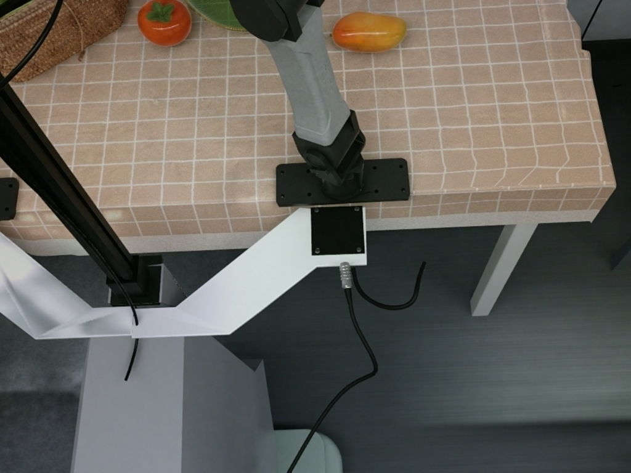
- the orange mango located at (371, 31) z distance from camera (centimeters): 114.6
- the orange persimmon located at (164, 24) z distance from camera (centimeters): 116.8
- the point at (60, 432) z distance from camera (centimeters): 170.9
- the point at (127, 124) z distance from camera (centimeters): 116.2
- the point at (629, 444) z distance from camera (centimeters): 164.3
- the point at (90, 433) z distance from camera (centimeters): 100.0
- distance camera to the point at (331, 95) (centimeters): 90.5
